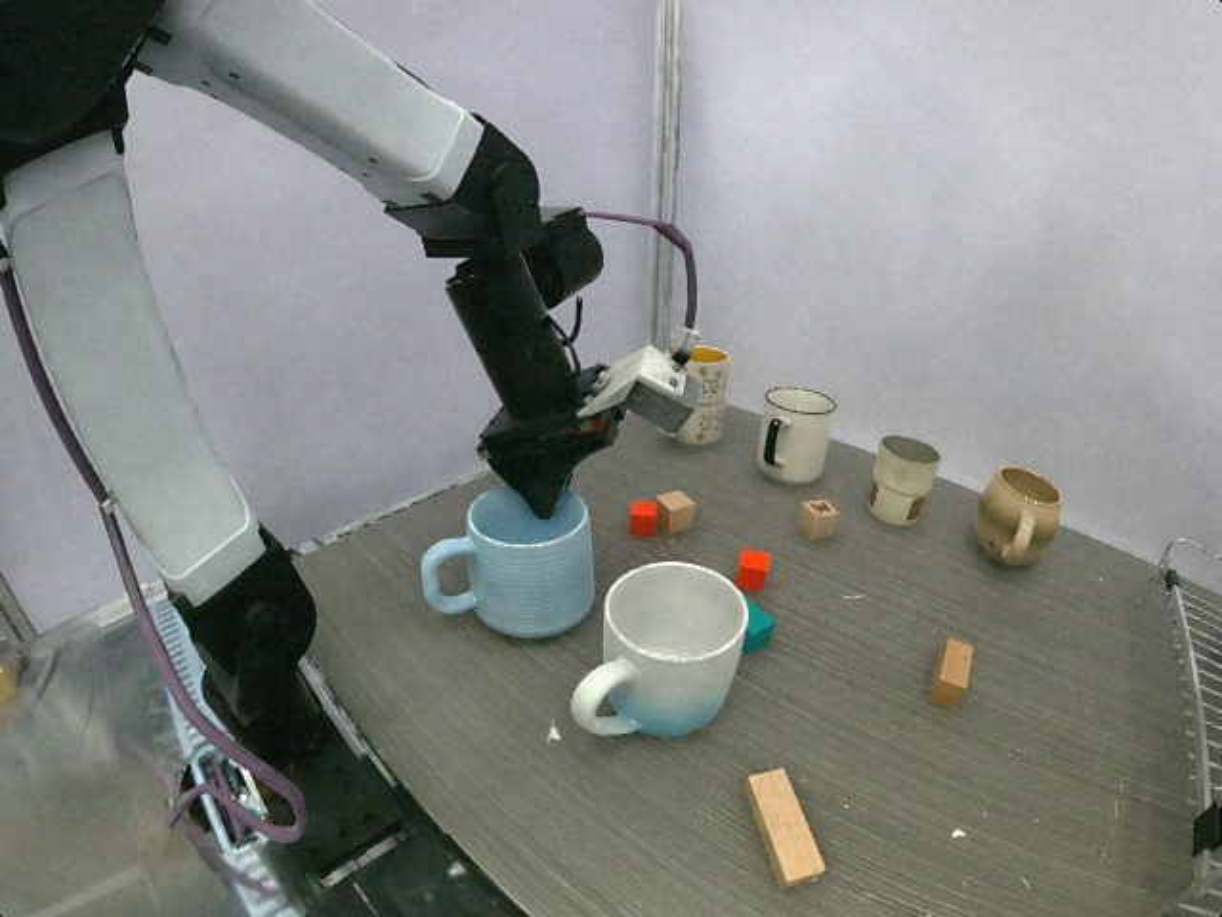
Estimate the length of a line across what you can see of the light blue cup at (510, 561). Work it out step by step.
Actual size ≈ 12.5 cm
Endpoints: (422, 561), (591, 561)
Size in the image = 591 − 422 = 169 px
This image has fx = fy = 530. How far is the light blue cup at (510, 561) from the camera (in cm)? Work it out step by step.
Distance from the camera = focal length × actual size ÷ size in the image = 530 × 12.5 ÷ 169 = 39.2 cm
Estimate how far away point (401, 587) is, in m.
0.438
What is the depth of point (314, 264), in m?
0.466
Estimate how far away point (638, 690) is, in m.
0.288
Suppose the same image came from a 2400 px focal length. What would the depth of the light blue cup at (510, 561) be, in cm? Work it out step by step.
Distance from the camera = focal length × actual size ÷ size in the image = 2400 × 12.5 ÷ 169 = 177.5 cm
